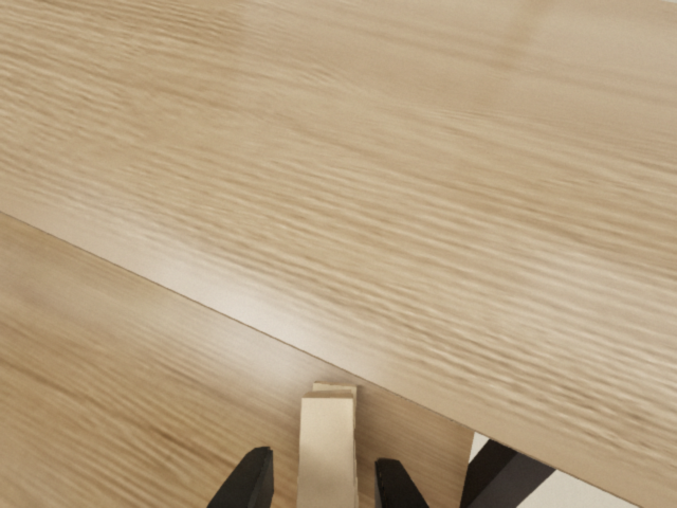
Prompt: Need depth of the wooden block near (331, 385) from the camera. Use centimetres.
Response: Close to 17.1 centimetres.

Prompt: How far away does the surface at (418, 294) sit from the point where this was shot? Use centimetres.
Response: Around 7.3 centimetres.

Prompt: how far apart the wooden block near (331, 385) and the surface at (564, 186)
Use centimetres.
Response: About 16.2 centimetres, straight-line.

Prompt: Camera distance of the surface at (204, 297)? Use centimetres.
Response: It's about 7.4 centimetres away.

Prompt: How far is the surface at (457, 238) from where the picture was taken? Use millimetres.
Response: 78 millimetres.

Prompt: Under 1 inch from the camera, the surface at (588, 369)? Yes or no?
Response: No.

